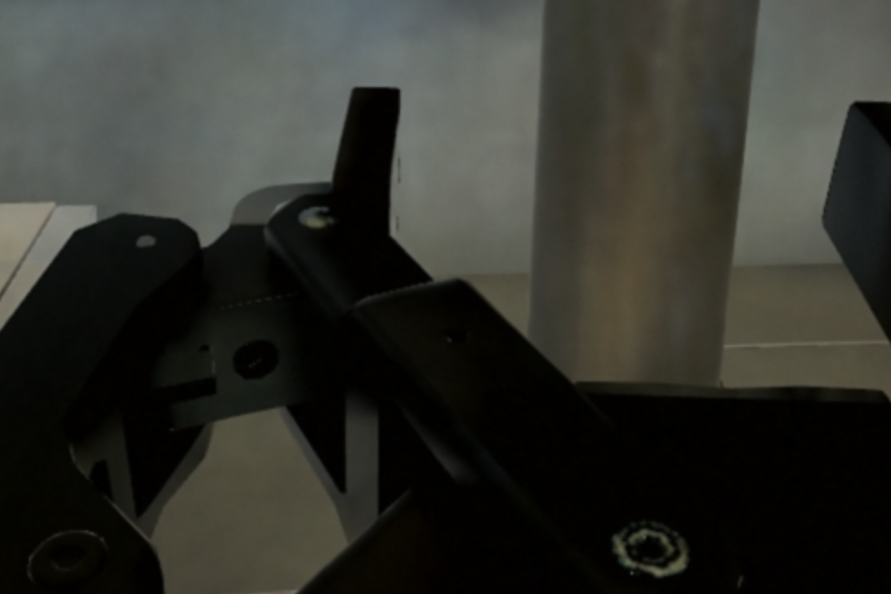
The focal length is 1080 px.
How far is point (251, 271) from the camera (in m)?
0.118
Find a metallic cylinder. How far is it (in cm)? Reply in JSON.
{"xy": [640, 207], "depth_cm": 15.3}
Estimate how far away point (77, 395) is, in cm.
9.2
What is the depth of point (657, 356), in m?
0.160
